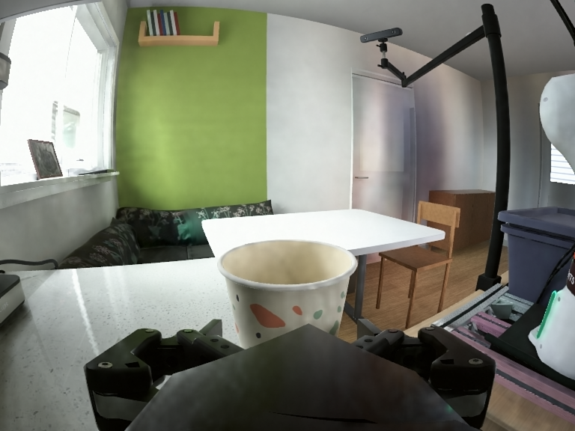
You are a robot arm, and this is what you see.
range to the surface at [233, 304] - 6.3 inches
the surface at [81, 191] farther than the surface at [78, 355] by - 38.3 inches
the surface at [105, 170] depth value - 48.6 inches
